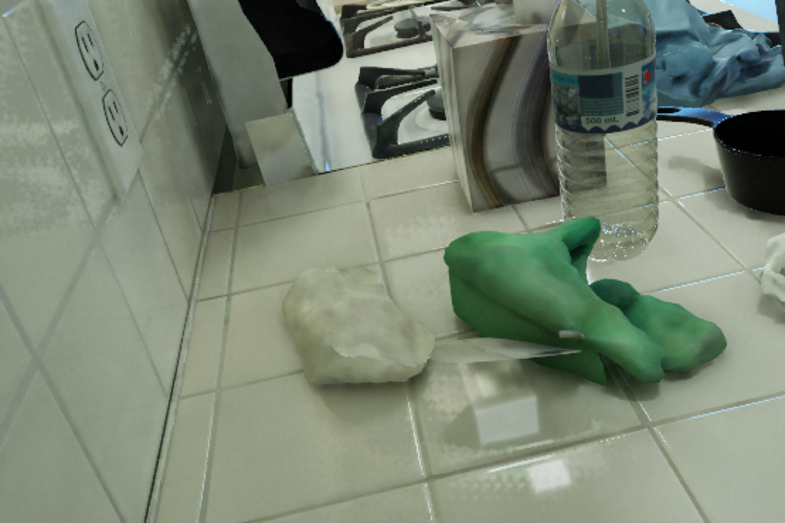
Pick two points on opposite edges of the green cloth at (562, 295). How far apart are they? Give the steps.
True span ≈ 14.1 cm
Opposite edges: (449, 279), (694, 315)
Span in the image = sqrt((694 - 449)^2 + (315 - 279)^2) = 248 px
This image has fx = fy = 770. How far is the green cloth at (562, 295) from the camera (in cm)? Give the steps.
Distance from the camera = focal length * true span / span in the image = 770 * 14.1 / 248 = 43.8 cm
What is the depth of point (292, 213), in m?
0.65
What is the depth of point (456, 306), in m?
0.47
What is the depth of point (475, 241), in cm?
46.3
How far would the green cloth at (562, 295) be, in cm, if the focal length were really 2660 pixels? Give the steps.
Distance from the camera = focal length * true span / span in the image = 2660 * 14.1 / 248 = 151.2 cm
